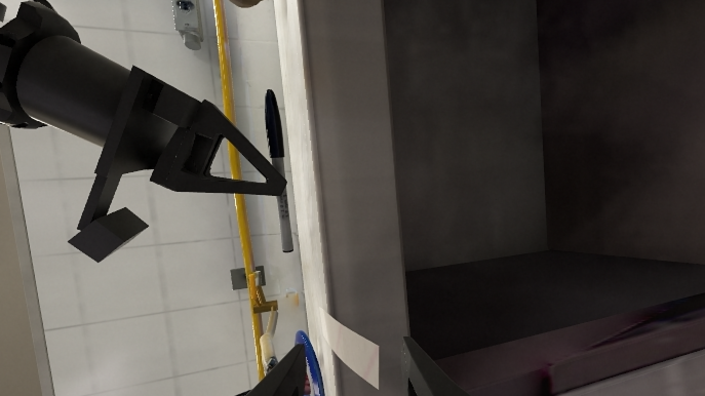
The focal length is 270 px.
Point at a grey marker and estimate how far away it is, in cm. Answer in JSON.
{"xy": [284, 209], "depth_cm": 23.9}
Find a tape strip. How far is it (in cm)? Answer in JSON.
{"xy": [337, 338], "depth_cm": 12.5}
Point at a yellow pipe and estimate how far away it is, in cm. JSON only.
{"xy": [227, 90], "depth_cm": 60.2}
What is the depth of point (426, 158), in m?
0.773
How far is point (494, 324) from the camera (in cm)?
37.2
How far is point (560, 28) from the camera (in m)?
0.785
